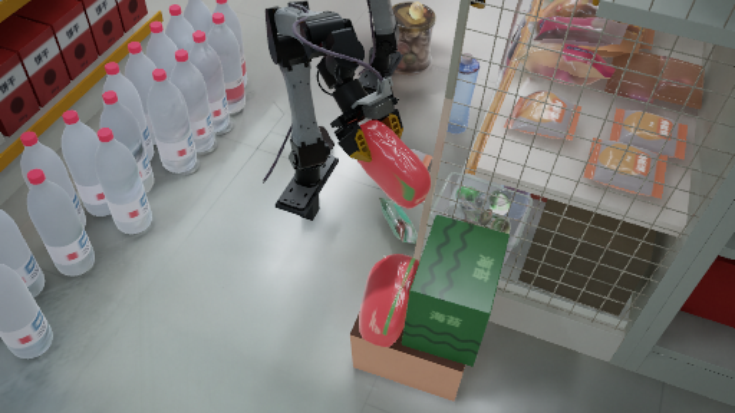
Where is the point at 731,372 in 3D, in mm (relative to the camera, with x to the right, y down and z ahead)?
(760, 346, 1408)

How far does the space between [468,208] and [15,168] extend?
1199 mm

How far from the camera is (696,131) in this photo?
1.401 meters

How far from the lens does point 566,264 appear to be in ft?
4.705

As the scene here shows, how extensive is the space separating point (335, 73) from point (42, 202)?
0.745 m

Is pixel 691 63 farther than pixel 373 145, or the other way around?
pixel 691 63

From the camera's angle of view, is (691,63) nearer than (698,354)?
No

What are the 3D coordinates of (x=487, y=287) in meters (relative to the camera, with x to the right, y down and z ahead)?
(0.225, 0.152, 1.263)

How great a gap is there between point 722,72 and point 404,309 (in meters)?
0.789

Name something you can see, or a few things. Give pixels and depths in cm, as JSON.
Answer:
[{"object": "green pack", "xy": [467, 255], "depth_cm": 131.1}, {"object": "red bag", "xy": [398, 185], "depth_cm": 120.1}]

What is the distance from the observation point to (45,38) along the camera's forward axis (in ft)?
5.880

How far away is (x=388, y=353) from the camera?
4.634ft

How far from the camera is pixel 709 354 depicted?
56.21 inches

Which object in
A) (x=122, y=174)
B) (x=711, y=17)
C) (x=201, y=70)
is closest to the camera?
(x=711, y=17)

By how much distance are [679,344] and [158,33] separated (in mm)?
1492

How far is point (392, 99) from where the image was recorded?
1.176 meters

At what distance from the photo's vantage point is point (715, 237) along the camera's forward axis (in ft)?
3.859

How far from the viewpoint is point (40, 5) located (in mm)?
1860
